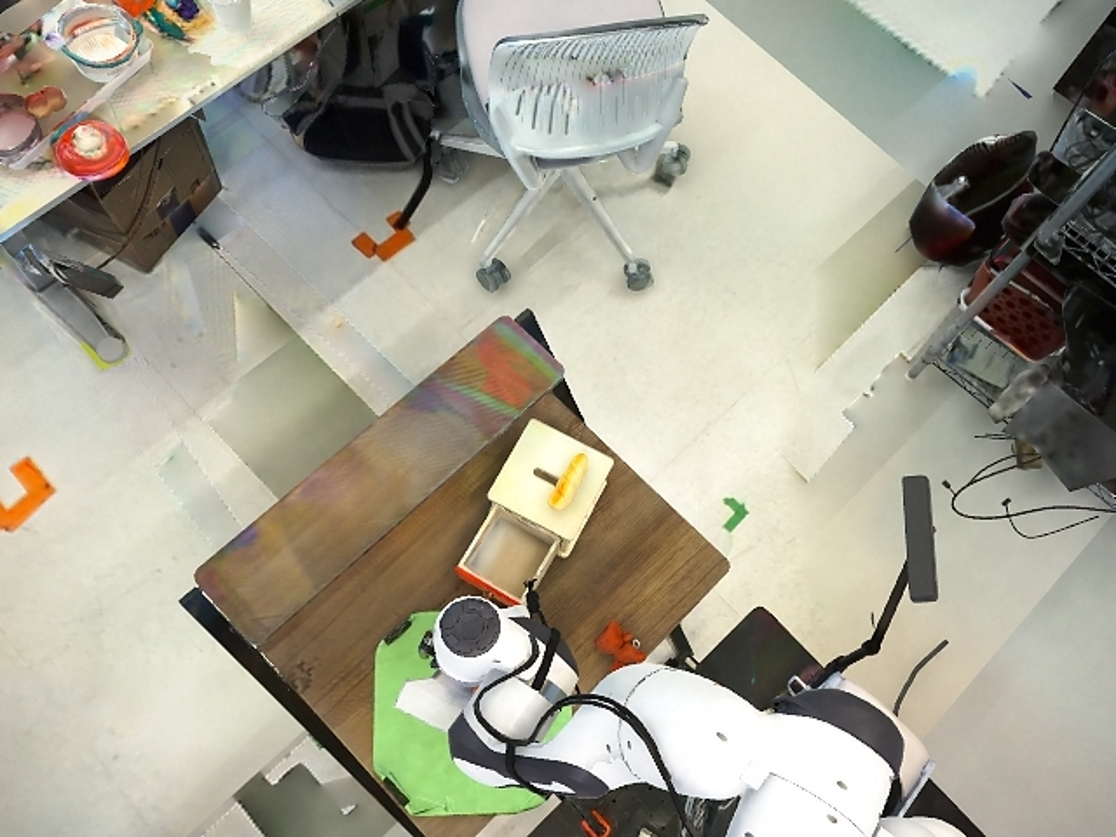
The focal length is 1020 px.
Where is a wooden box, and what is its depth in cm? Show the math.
Pixel: (522, 469)
Endpoints: (530, 521), (573, 439)
Size in the image = √((573 - 530)² + (521 - 439)²) = 93 px
Physical size ≈ 14.9 cm
Distance from the camera = focal length · physical size / size in the image = 1020 · 14.9 / 93 = 163.4 cm
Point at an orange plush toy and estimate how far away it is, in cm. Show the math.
Pixel: (612, 633)
Endpoints: (606, 626), (628, 662)
Size in the image = √((628 - 606)² + (662 - 626)²) = 42 px
Physical size ≈ 6.4 cm
Distance from the camera = focal length · physical size / size in the image = 1020 · 6.4 / 42 = 155.4 cm
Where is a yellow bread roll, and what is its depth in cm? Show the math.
Pixel: (555, 501)
Endpoints: (554, 510), (583, 453)
Size in the image = √((583 - 554)² + (510 - 453)²) = 64 px
Physical size ≈ 10.0 cm
Distance from the camera = focal length · physical size / size in the image = 1020 · 10.0 / 64 = 159.4 cm
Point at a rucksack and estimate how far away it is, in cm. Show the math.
Pixel: (354, 122)
Endpoints: (317, 72), (432, 154)
Size in the image = √((432 - 317)² + (154 - 72)²) = 141 px
Physical size ≈ 35.0 cm
Distance from the camera = focal length · physical size / size in the image = 1020 · 35.0 / 141 = 253.2 cm
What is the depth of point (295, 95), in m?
2.780
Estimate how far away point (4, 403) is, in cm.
239.7
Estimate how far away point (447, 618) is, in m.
1.157
